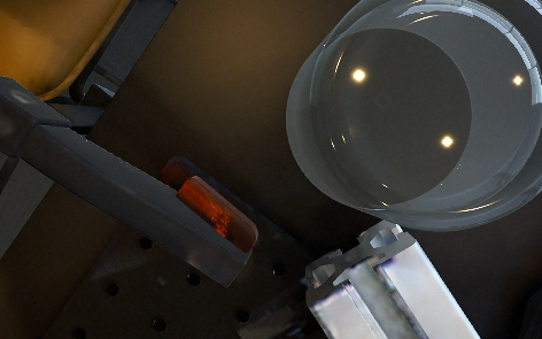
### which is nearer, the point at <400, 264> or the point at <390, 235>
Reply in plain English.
The point at <400, 264> is closer to the camera.

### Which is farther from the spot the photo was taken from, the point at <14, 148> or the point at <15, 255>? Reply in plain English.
The point at <15, 255>.

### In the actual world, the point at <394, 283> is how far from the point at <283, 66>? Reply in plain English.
Looks like 9.6 centimeters.

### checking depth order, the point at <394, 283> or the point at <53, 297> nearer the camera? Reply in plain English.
The point at <394, 283> is nearer the lens.

